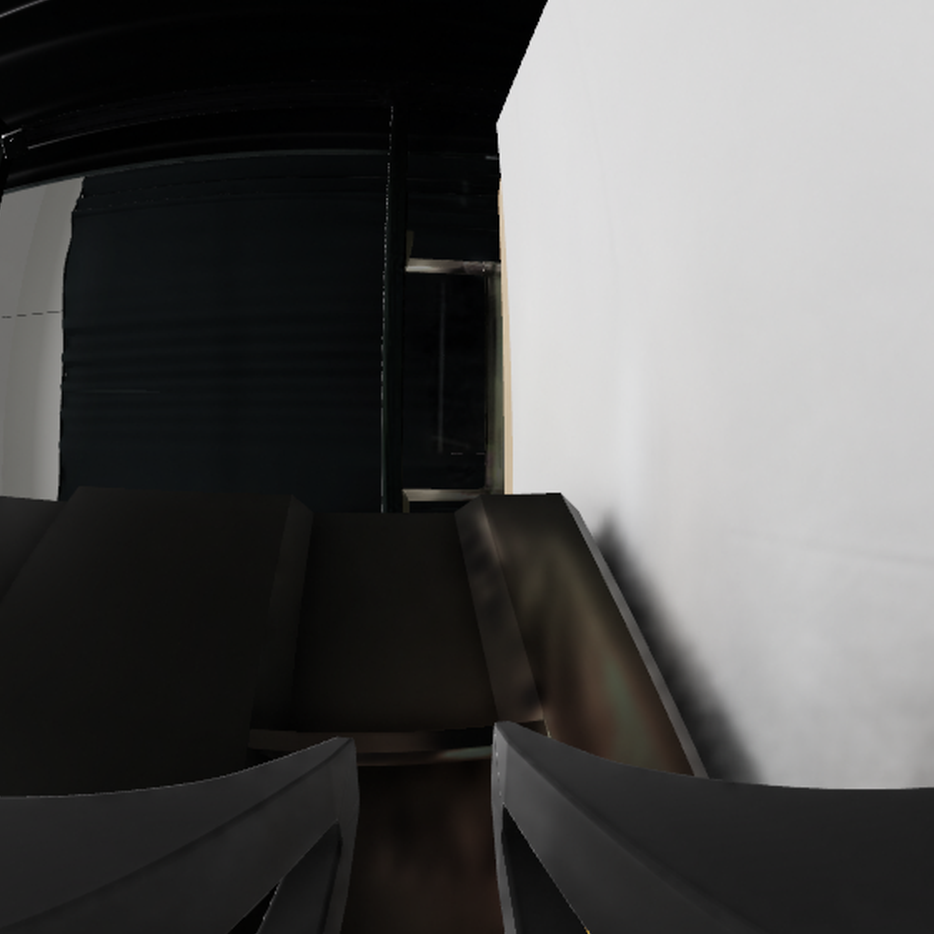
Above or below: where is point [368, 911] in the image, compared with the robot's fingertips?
below

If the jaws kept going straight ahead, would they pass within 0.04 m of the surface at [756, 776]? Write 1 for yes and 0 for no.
0

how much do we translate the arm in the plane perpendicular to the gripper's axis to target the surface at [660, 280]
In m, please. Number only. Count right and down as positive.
(0.071, -0.104)

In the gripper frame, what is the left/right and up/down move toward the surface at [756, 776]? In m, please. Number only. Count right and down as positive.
(0.079, 0.031)

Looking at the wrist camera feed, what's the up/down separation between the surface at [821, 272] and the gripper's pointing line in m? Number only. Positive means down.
-0.085

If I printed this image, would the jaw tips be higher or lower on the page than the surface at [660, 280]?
lower

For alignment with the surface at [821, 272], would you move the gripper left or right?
right

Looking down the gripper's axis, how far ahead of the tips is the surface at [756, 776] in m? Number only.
0.020

